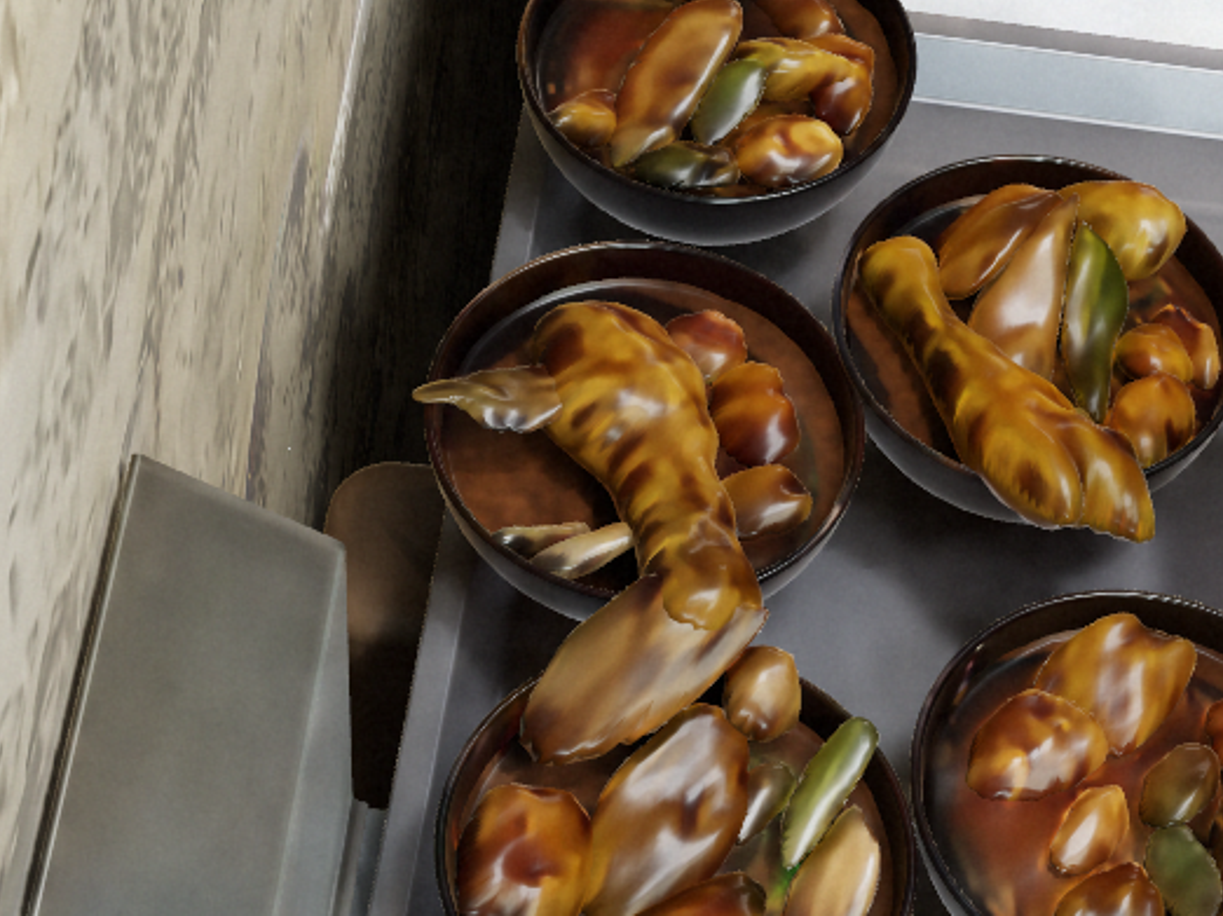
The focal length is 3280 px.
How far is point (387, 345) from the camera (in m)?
1.257
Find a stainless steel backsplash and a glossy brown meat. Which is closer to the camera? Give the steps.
Stainless steel backsplash: pixel (228, 678), depth ≈ 67.8 cm
Glossy brown meat: pixel (1025, 418), depth ≈ 78.9 cm
Compare the depths: 67.8 < 78.9
Closer: stainless steel backsplash
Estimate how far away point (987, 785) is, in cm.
75.8
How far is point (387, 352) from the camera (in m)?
1.260
